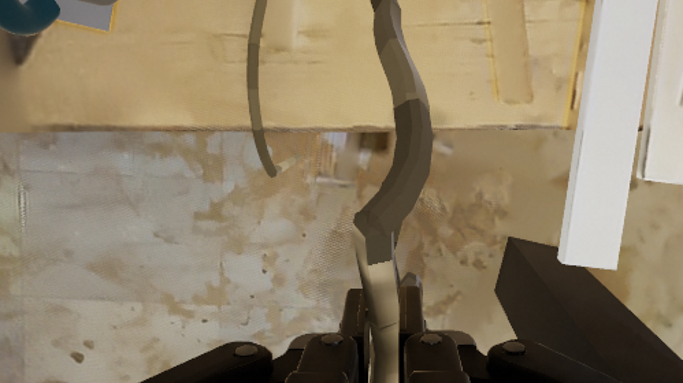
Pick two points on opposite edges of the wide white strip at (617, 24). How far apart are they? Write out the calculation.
Physical size: about 5.2 cm
Edge pixels: (592, 21), (652, 30)
Apparent size = sqrt((652 - 592)^2 + (30 - 21)^2) = 61 px
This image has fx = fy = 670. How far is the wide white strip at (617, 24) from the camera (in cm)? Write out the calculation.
Depth = focal length * physical size / apparent size = 670 * 5.2 / 61 = 57.1 cm
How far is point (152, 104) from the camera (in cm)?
61.2
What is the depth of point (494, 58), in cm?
60.9
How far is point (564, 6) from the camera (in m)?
0.603
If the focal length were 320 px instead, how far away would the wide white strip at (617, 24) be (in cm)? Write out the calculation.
Depth = focal length * physical size / apparent size = 320 * 5.2 / 61 = 27.3 cm
